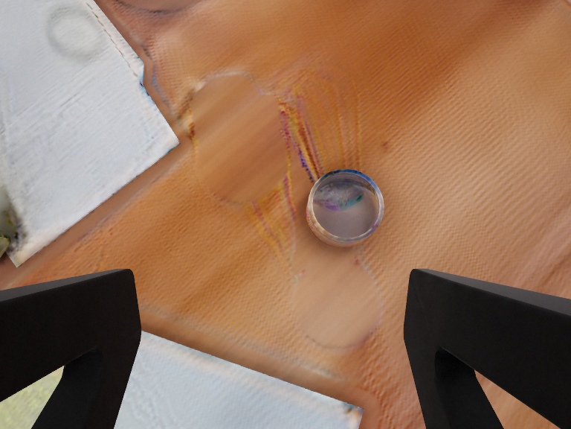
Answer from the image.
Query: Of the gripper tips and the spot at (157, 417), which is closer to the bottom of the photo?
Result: the spot at (157, 417)
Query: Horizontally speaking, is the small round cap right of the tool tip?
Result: yes
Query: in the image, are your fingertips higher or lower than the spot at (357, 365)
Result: higher
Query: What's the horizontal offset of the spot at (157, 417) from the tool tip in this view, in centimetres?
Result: 4.0 cm left
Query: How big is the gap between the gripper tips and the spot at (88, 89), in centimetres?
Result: about 13.6 cm
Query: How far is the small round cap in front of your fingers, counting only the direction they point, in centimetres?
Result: about 8.2 cm
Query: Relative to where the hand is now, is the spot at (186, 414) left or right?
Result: left
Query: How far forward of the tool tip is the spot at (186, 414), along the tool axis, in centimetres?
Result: about 3.9 cm
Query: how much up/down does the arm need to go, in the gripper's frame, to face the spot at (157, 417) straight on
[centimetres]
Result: 6.8 cm down
